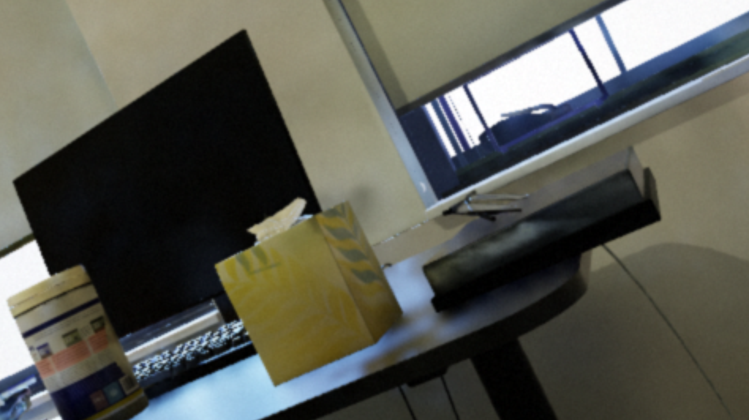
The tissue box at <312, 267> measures 15 centimetres across.
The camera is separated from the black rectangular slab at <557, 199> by 74 centimetres.
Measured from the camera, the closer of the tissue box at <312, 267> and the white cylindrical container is the tissue box.
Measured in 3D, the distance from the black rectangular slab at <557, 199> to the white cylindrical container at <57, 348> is 67 centimetres.
